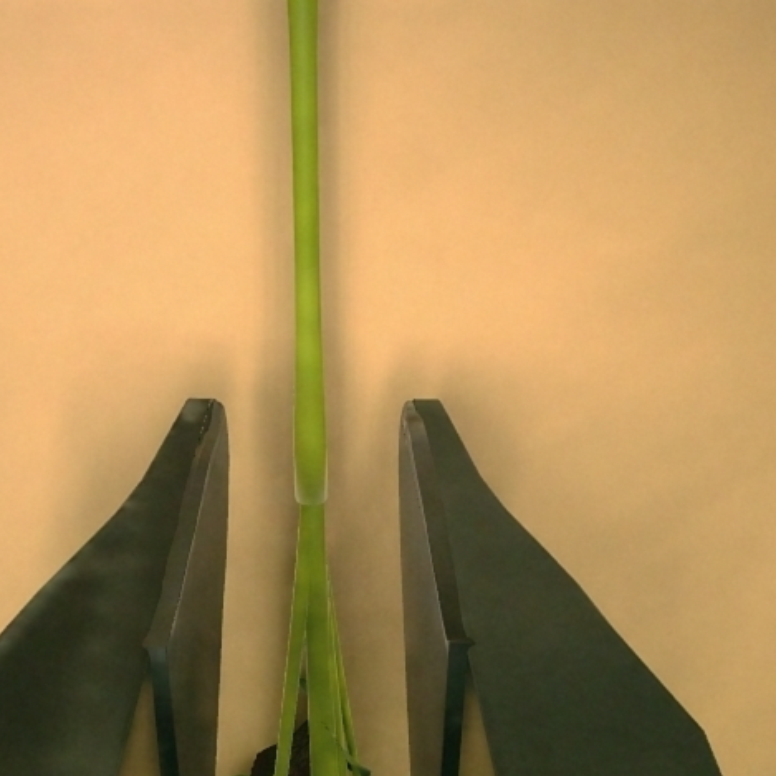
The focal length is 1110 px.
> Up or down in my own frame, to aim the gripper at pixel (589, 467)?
Down.
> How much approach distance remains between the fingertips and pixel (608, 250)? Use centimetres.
2.3 centimetres.
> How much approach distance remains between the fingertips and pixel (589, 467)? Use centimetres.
2.4 centimetres.
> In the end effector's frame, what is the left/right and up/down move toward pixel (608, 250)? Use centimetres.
4.8 centimetres right, then 2.9 centimetres up.
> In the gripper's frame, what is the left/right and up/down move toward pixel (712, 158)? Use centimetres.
6.2 centimetres right, then 4.5 centimetres up.
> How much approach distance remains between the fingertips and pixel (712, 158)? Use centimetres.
2.3 centimetres.
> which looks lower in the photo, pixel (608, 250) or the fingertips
The fingertips.
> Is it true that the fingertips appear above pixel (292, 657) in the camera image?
Yes.
